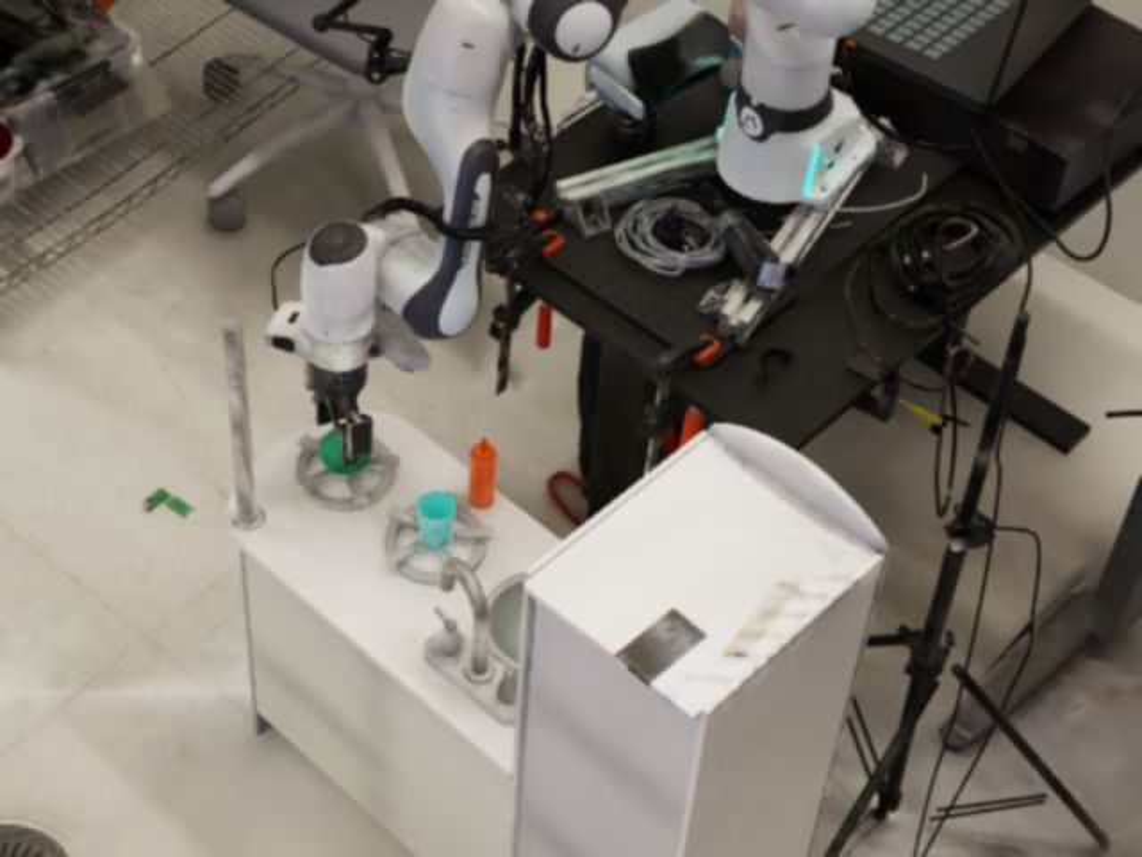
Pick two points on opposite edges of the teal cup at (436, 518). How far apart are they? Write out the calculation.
Physical size: about 7.7 cm
Endpoints: (436, 491), (436, 551)
Apparent size = 551 - 491 = 60 px
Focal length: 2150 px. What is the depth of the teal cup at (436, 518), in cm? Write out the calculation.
Distance from the camera = focal length * physical size / apparent size = 2150 * 7.7 / 60 = 275.9 cm
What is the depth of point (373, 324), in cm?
261.8
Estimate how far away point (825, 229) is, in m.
2.813
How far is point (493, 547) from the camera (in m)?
2.768
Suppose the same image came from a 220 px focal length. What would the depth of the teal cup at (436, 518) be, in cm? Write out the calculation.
Distance from the camera = focal length * physical size / apparent size = 220 * 7.7 / 60 = 28.2 cm
